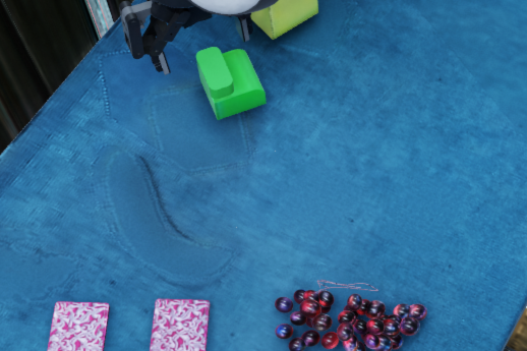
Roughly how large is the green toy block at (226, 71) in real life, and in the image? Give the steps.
True size ≈ 8.0 cm
Opposite edges: (215, 46), (243, 110)
Apparent size = sqrt((243 - 215)^2 + (110 - 46)^2) = 70 px
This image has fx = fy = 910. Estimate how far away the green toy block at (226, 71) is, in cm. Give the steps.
Depth = focal length * true size / apparent size = 910 * 8.0 / 70 = 104.0 cm
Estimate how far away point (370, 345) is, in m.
0.92
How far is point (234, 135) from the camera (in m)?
1.07
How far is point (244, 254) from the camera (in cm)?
100.3
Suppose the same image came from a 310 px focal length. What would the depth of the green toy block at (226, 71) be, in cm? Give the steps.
Depth = focal length * true size / apparent size = 310 * 8.0 / 70 = 35.4 cm
